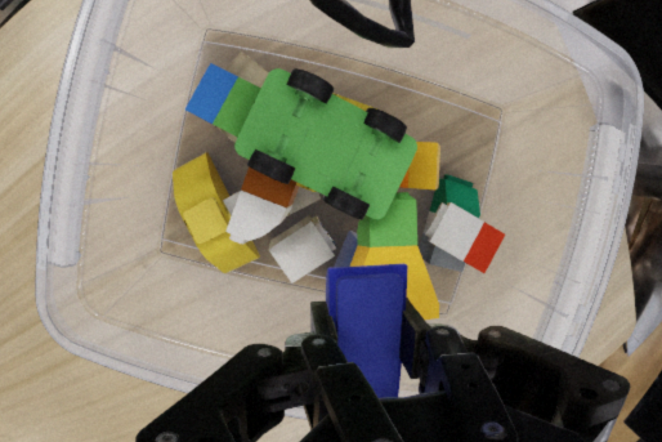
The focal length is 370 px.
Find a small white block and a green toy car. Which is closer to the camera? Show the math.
Small white block: at (309, 232), depth ≈ 27.4 cm
Green toy car: at (305, 125), depth ≈ 19.9 cm
Comparison: 19.9 < 27.4
Closer: green toy car
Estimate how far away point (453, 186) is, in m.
0.278
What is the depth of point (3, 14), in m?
0.367
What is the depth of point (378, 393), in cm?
14.6
